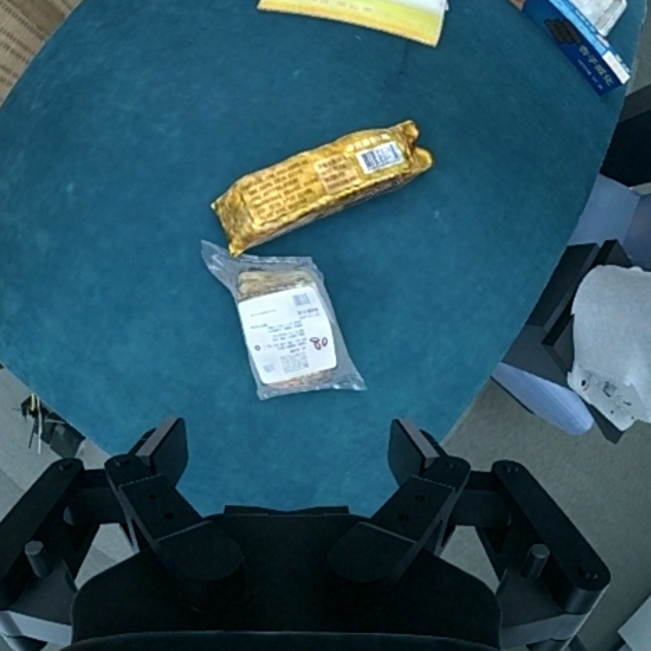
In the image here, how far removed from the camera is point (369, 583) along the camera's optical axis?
0.047 m

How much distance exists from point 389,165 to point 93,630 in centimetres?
31.9

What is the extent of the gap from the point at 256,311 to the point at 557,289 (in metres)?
0.353

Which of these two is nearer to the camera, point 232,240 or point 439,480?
point 439,480

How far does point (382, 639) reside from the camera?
2.3 cm

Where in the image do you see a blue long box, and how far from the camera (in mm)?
[587,72], 319 mm

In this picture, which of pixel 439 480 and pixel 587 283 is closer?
pixel 439 480

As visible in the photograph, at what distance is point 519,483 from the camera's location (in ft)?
0.284

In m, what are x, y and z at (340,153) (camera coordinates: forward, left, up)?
(0.274, -0.015, 0.141)

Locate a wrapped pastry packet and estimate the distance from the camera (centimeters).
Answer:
[293, 328], 27.7 centimeters

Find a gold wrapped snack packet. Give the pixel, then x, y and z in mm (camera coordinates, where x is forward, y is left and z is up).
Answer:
(283, 183), at (273, 31, 114)

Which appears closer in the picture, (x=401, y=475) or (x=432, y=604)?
(x=432, y=604)

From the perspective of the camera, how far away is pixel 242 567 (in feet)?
0.163

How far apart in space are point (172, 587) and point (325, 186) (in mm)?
278

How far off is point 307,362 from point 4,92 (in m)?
0.874

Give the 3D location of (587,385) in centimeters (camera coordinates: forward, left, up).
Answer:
(34.3, -31.0, -6.2)

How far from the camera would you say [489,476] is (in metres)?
0.098

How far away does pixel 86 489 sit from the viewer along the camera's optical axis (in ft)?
0.265

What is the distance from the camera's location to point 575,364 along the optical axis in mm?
338

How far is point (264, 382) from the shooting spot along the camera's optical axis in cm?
28.6
